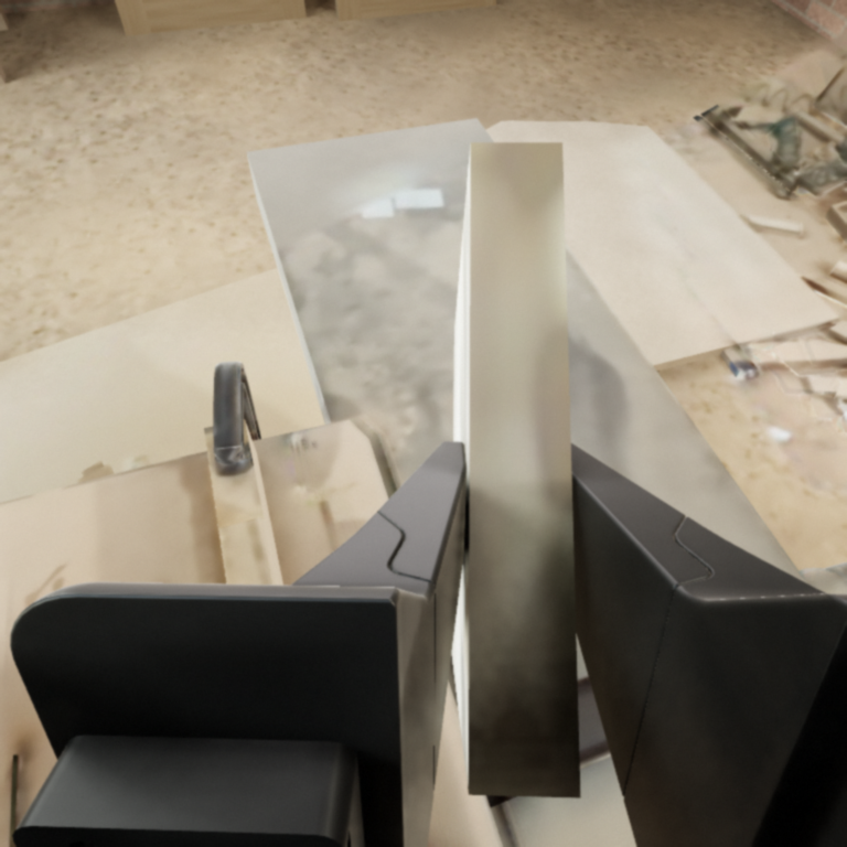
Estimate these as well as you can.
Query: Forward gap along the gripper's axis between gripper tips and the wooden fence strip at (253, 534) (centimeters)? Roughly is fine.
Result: 21
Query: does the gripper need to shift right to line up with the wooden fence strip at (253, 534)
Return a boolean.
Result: false
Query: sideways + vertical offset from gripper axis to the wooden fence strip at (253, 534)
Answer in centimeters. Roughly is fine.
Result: left 13 / down 18
